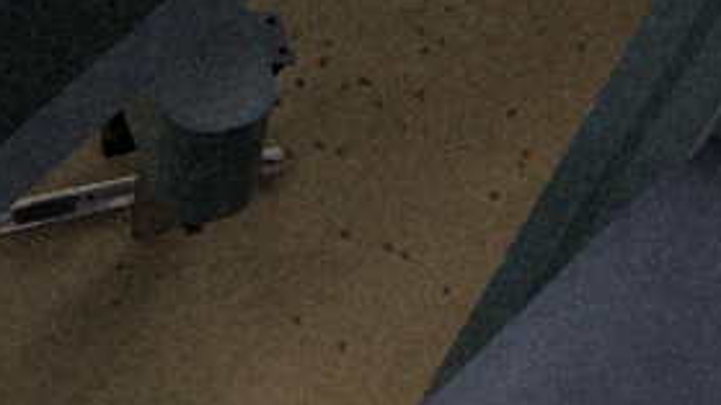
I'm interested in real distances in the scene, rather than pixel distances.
The straight-line distance between the spot at pixel 443,339 and the spot at pixel 543,47 is seventeen centimetres.
The estimated depth of the spot at pixel 443,339 from the camera is two hundred one centimetres.
The camera is separated from the spot at pixel 303,58 by two hundred eight centimetres.
The distance separating the spot at pixel 407,246 and the spot at pixel 303,58 is roughly eleven centimetres.
